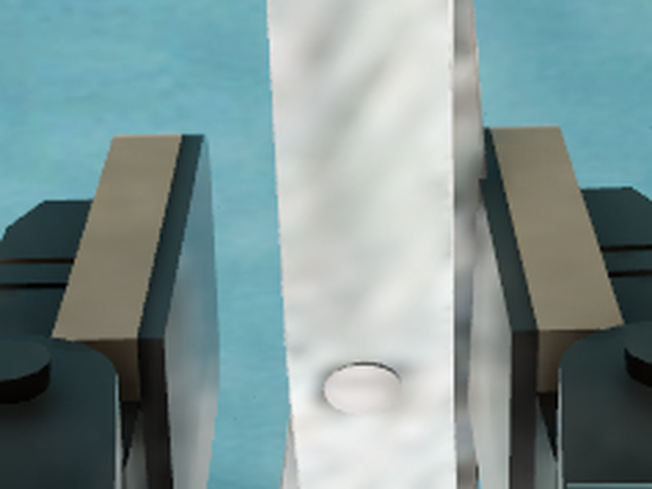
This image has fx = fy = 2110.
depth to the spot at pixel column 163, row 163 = 0.147 m
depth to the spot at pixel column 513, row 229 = 0.135 m
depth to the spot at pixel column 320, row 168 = 0.138 m
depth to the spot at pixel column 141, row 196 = 0.142 m
